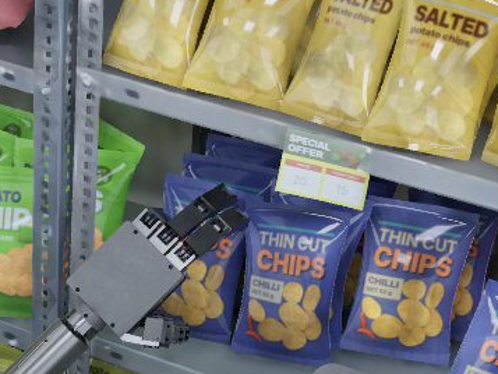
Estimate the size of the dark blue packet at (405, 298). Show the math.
Physical size ≈ 20.6 cm
Edges: (394, 357), (424, 203)
Apparent size = √((424 - 394)² + (357 - 203)²) = 157 px
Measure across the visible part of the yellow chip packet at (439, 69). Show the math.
Physical size ≈ 11.1 cm
Edges: (392, 55), (486, 83)
Apparent size = √((486 - 392)² + (83 - 55)²) = 98 px
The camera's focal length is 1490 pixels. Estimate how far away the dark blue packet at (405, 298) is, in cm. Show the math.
Depth = focal length · physical size / apparent size = 1490 · 20.6 / 157 = 195.5 cm
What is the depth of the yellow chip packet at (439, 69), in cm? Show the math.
Depth = focal length · physical size / apparent size = 1490 · 11.1 / 98 = 168.8 cm
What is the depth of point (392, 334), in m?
1.944
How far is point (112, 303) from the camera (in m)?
1.736
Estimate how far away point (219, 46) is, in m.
1.733
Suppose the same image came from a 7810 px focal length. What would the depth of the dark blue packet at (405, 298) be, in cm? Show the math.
Depth = focal length · physical size / apparent size = 7810 · 20.6 / 157 = 1024.8 cm
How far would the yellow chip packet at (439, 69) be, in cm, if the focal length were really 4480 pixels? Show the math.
Depth = focal length · physical size / apparent size = 4480 · 11.1 / 98 = 507.4 cm
